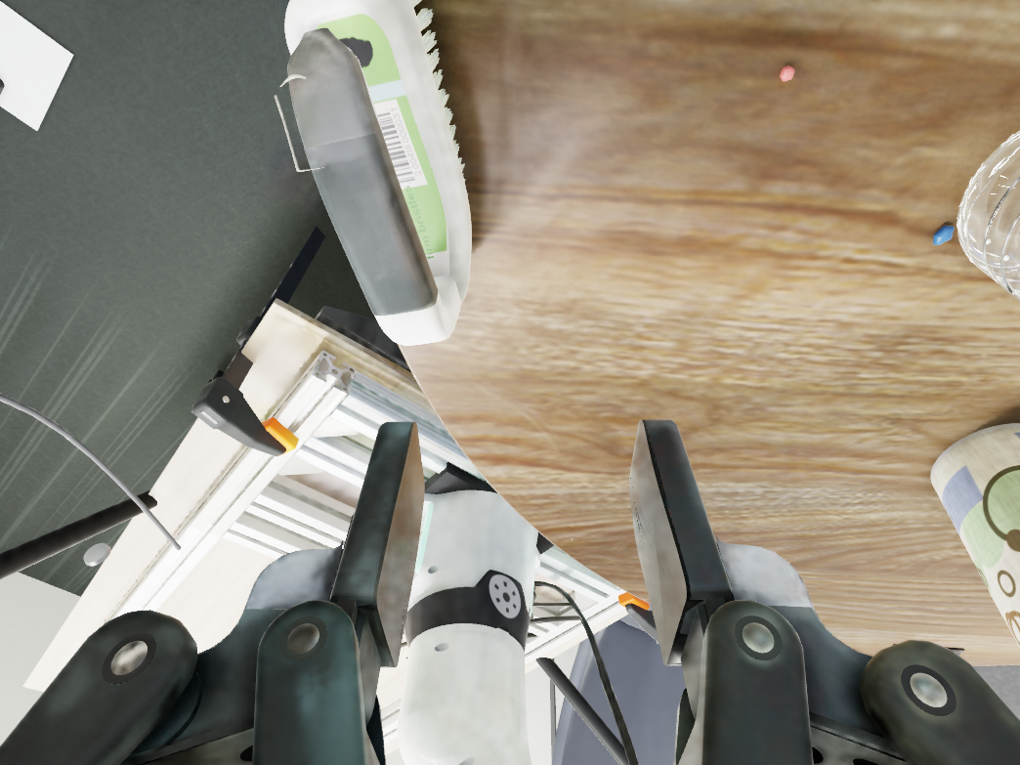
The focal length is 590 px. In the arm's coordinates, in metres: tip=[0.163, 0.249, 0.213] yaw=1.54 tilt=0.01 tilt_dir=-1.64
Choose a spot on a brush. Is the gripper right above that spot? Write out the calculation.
Brush: pixel (350, 74)
Where the gripper would land: (526, 202)
Error right in the picture ≈ -0.041 m
Error up in the picture ≈ 0.056 m
Picture right, in the arm's axes = (cos(yaw), sin(yaw)) = (cos(1.54), sin(1.54)) = (0.031, 1.000)
Picture up, in the arm's axes = (-sin(yaw), cos(yaw)) = (-1.000, 0.031)
Move = error right × picture right + error up × picture up = -0.041 × (0.031, 1.000) + 0.056 × (-1.000, 0.031) = (-0.057, -0.039) m
Goal = tip + move = (0.163, 0.249) + (-0.057, -0.039) = (0.106, 0.210) m
Distance to move = √((-0.057)² + (-0.039)²) = 0.069 m
Lined up (within 0.02 m)? 0.069 ≥ 0.02, so no
